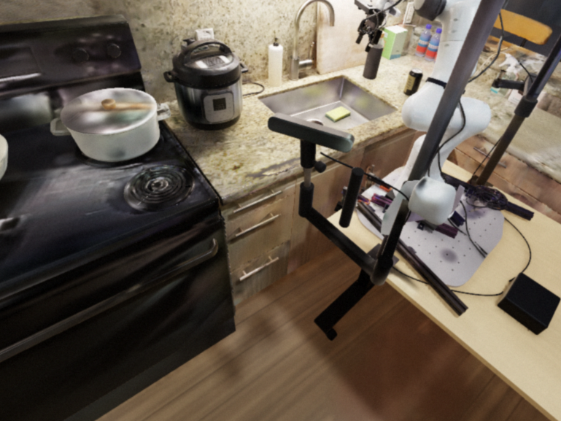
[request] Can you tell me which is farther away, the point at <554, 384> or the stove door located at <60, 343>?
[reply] the stove door located at <60, 343>
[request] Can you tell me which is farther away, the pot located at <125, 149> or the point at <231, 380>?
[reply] the point at <231, 380>
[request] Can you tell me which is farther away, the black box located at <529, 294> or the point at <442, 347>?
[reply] the point at <442, 347>
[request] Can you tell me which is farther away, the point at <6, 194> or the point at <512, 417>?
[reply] the point at <512, 417>
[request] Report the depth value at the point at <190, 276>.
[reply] 1074 mm
